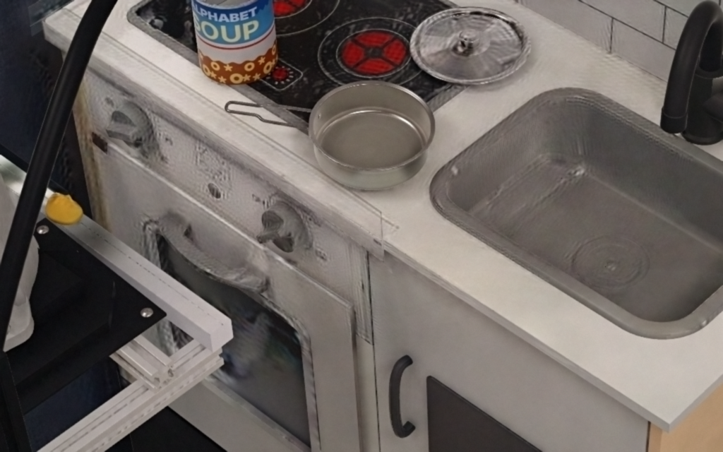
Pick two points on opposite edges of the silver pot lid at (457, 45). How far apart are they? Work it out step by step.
Actual span ≈ 9.8 cm
Edge pixels: (409, 45), (530, 45)
Apparent span = 530 - 409 = 121 px
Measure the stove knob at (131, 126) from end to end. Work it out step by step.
Actual span ≈ 4.2 cm
Edge pixels: (111, 116), (154, 137)
Apparent span = sqrt((154 - 111)^2 + (137 - 116)^2) = 48 px
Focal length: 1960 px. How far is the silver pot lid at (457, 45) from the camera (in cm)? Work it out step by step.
Depth = focal length * actual span / apparent span = 1960 * 9.8 / 121 = 158.7 cm
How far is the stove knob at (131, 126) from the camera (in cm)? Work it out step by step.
Depth = focal length * actual span / apparent span = 1960 * 4.2 / 48 = 171.5 cm
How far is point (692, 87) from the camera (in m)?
1.47
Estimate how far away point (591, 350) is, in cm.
135.7
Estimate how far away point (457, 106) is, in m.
1.54
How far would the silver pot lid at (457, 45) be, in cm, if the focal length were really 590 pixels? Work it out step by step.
Depth = focal length * actual span / apparent span = 590 * 9.8 / 121 = 47.8 cm
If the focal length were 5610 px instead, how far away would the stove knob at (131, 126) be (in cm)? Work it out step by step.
Depth = focal length * actual span / apparent span = 5610 * 4.2 / 48 = 490.9 cm
